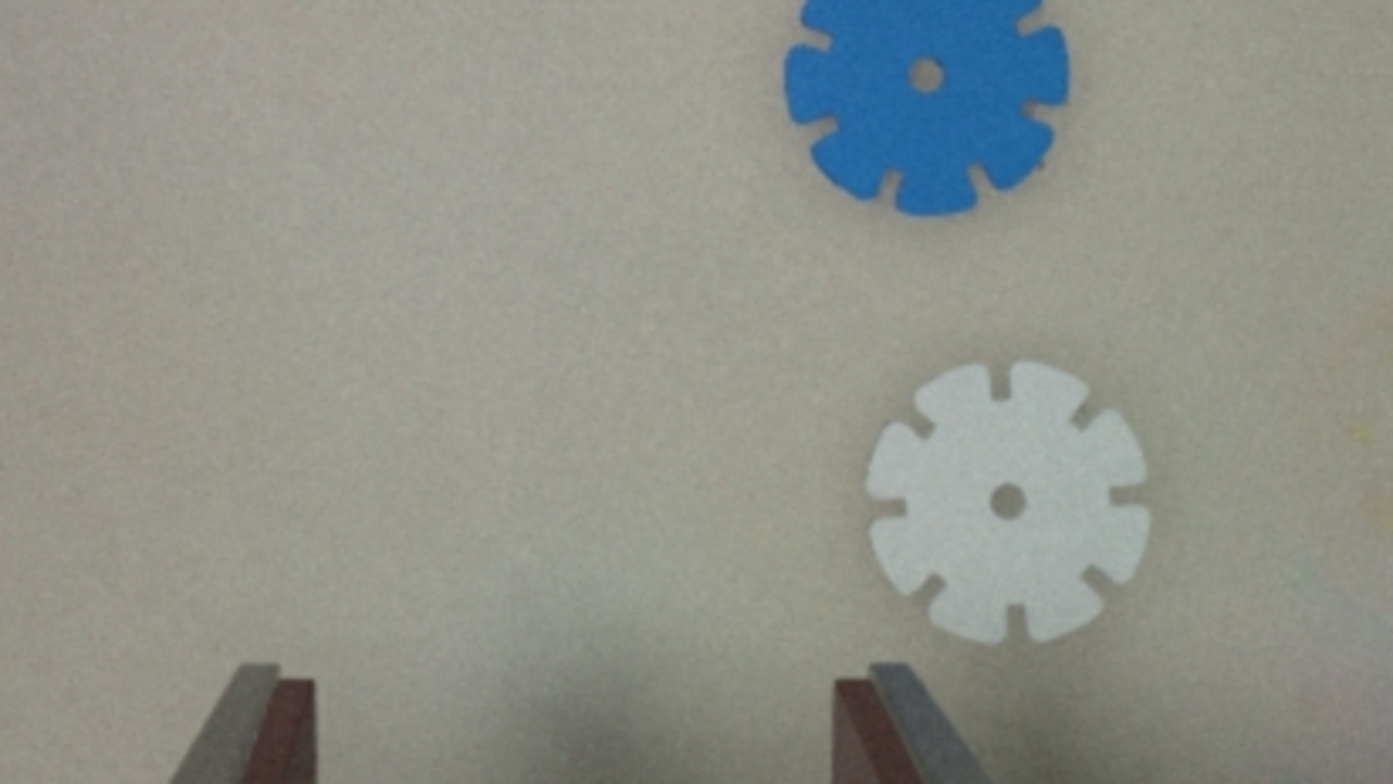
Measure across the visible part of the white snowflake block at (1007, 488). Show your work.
Real size ≈ 2.8 cm
Edges: (1007, 364), (1007, 604)
Size in the image = 604 − 364 = 240 px
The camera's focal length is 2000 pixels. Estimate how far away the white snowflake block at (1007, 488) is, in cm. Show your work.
Distance from the camera = focal length × real size / size in the image = 2000 × 2.8 / 240 = 23.3 cm
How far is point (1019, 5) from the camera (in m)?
0.236
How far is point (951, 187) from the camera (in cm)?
23.5
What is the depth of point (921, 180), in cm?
23.5
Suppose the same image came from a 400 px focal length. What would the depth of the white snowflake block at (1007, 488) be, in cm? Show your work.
Distance from the camera = focal length × real size / size in the image = 400 × 2.8 / 240 = 4.7 cm
